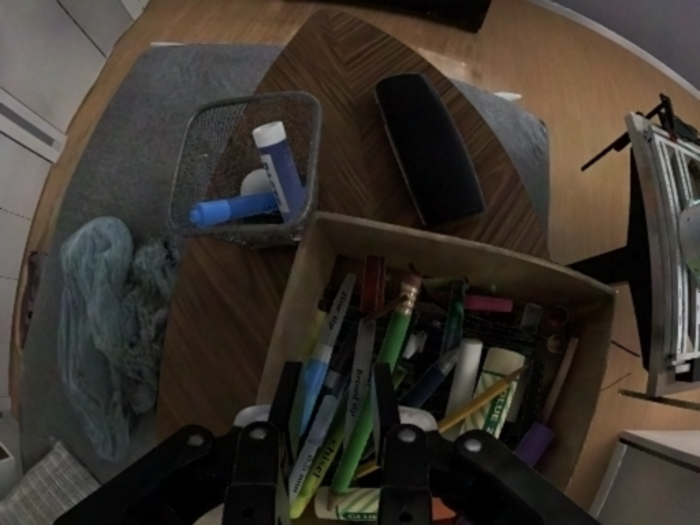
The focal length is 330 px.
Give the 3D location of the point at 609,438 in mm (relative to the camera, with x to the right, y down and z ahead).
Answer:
(1218, 826, 1043)

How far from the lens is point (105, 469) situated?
2.137 ft

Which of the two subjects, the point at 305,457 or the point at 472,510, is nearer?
the point at 472,510

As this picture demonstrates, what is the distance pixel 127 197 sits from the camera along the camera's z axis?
0.799m

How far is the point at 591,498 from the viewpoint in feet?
3.246

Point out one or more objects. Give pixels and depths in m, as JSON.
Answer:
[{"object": "green pencil", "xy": [360, 436], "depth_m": 0.188}, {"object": "blue marker", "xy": [264, 203], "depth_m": 0.240}, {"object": "blue glue stick", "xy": [278, 174], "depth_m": 0.224}, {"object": "black case", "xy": [442, 156], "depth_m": 0.257}, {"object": "wire mesh basket", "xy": [312, 177], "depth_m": 0.181}, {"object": "purple marker", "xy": [528, 451], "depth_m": 0.172}]

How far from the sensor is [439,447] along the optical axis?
0.084 metres

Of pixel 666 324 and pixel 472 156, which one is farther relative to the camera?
pixel 666 324

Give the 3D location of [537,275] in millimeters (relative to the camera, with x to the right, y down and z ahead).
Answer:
(120, 8, 186)

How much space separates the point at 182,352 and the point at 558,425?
327mm

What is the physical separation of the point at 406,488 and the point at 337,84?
35.6 centimetres

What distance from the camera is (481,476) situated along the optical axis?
6.9cm

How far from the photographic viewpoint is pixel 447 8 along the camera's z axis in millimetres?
1300

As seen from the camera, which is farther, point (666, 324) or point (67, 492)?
point (67, 492)

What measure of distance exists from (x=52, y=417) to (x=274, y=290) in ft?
3.681

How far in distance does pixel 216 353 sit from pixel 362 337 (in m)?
0.152

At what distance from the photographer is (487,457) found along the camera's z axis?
72 millimetres

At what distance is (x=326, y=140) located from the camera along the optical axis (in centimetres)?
30.7
